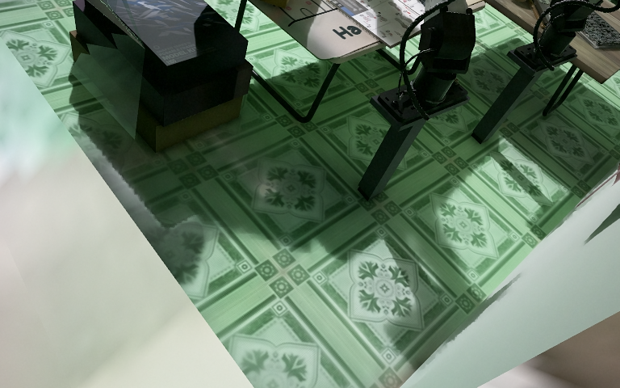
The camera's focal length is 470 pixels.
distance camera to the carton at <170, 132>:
39.1 inches
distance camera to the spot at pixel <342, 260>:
38.1 inches
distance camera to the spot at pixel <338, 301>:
35.7 inches
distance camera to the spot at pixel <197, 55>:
35.5 inches
